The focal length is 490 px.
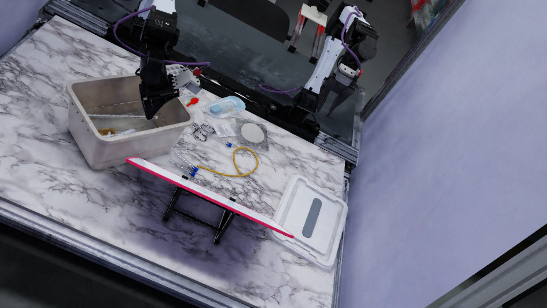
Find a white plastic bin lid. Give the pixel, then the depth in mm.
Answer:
[318, 215], 1527 mm

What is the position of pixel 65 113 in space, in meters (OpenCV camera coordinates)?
(-0.578, -0.114, 1.374)

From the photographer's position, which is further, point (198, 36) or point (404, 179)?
point (198, 36)

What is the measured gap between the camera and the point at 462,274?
100.4cm

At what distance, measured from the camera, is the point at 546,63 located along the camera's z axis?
1.062 m

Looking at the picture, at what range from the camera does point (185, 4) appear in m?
2.004

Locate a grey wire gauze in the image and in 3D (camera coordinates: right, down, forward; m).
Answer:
(254, 130), at (-0.066, -0.078, 1.659)

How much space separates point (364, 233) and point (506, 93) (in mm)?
566

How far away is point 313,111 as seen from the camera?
5.555 ft

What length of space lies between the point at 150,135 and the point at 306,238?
536 mm

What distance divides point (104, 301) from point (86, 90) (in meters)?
0.923

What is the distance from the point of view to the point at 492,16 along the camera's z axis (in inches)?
55.37

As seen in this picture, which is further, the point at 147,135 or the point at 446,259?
the point at 147,135

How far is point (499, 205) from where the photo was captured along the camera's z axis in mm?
993

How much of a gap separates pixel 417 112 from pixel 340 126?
16.36 inches

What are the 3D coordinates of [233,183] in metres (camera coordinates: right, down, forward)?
(-0.121, 0.087, 1.481)

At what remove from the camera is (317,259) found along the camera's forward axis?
1.407m

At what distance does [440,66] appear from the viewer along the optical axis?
1.574 m

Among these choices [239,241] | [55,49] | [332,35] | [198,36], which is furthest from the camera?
[198,36]

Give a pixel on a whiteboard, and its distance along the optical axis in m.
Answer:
[214,199], 1.093 m
